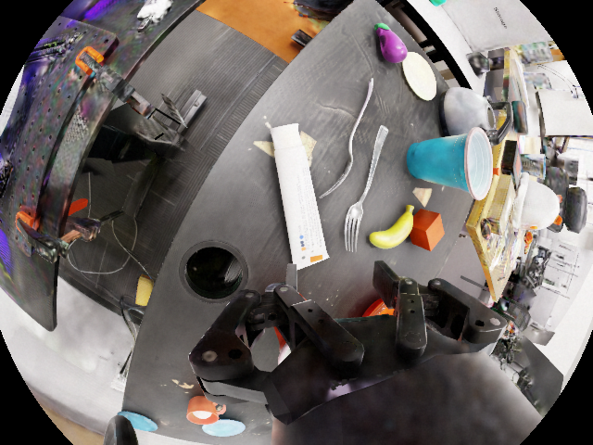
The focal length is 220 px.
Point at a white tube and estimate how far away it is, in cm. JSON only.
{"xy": [307, 236], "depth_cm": 25.8}
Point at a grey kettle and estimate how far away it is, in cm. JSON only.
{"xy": [475, 110], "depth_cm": 25.2}
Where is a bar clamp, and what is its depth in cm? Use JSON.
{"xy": [103, 76], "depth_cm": 11.0}
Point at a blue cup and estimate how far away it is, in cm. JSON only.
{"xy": [431, 164], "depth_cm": 25.8}
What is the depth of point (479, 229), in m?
0.418
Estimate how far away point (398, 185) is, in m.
0.315
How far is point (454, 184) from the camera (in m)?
0.237
